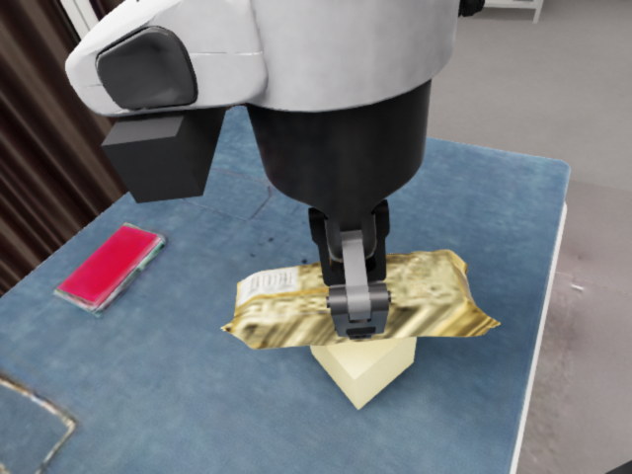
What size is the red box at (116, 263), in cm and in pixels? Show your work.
Actual span ~ 12.2 cm
Endpoints: (75, 305), (148, 232)
Span in pixels = sqrt((148 - 75)**2 + (305 - 232)**2) = 103 px
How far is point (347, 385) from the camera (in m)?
0.323
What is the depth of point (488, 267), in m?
0.424
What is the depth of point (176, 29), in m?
0.108
